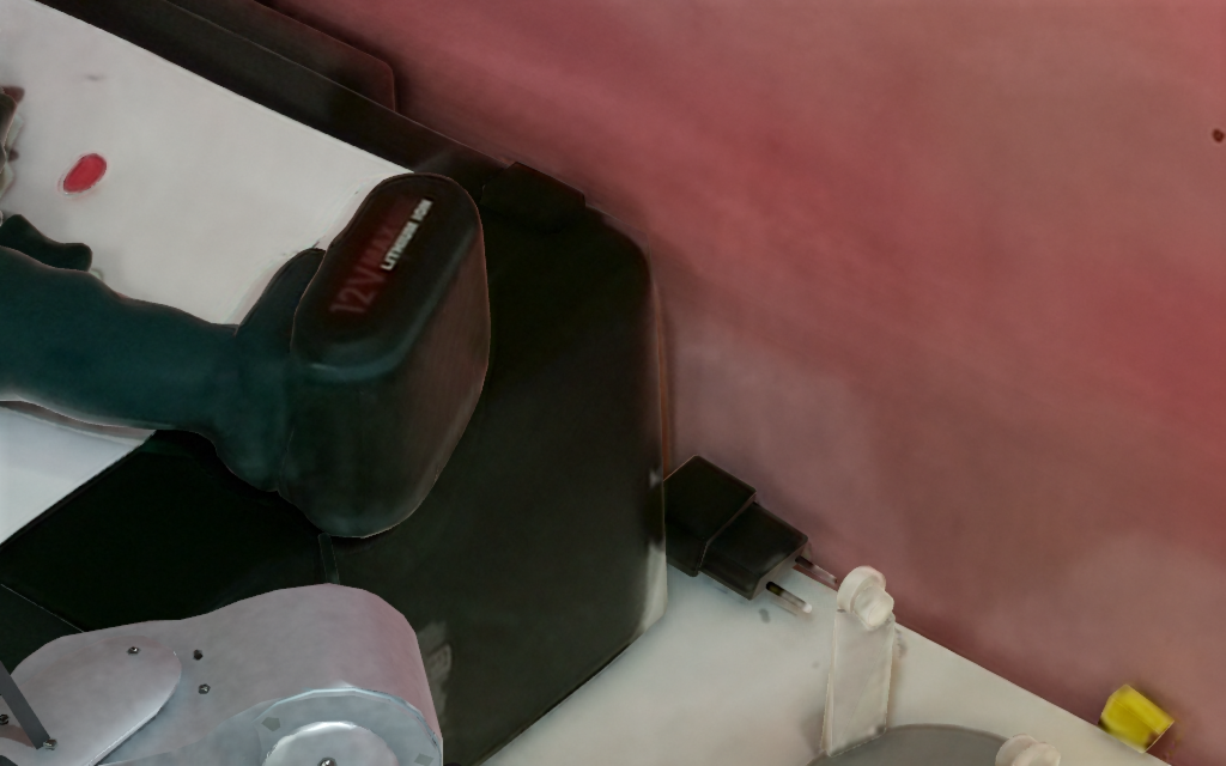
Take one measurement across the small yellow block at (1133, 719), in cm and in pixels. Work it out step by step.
Real span ≈ 1.6 cm
Endpoints: (1119, 739), (1148, 700)
Span in pixels = √((1148 - 1119)² + (739 - 700)²) = 49 px
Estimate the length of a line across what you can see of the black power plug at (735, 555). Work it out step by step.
Real span ≈ 3.1 cm
Endpoints: (719, 584), (764, 507)
Span in pixels = √((764 - 719)² + (584 - 507)²) = 89 px
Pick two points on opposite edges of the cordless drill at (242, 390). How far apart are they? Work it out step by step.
Real span ≈ 13.4 cm
Endpoints: (49, 409), (487, 368)
Span in pixels = √((487 - 49)² + (409 - 368)²) = 440 px
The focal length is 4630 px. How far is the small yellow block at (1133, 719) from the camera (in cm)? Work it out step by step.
Depth = focal length · real span / span in pixels = 4630 · 1.6 / 49 = 151.2 cm
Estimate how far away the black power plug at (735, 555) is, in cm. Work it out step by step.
Depth = focal length · real span / span in pixels = 4630 · 3.1 / 89 = 161.3 cm
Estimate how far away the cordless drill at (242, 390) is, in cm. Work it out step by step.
Depth = focal length · real span / span in pixels = 4630 · 13.4 / 440 = 141.0 cm
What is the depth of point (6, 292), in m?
1.402
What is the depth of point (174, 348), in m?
1.377
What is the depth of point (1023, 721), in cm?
154.1
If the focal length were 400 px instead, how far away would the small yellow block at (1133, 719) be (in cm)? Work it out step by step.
Depth = focal length · real span / span in pixels = 400 · 1.6 / 49 = 13.1 cm
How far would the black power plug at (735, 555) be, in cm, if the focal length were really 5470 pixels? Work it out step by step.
Depth = focal length · real span / span in pixels = 5470 · 3.1 / 89 = 190.5 cm
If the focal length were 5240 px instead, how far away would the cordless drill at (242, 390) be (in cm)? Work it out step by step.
Depth = focal length · real span / span in pixels = 5240 · 13.4 / 440 = 159.6 cm
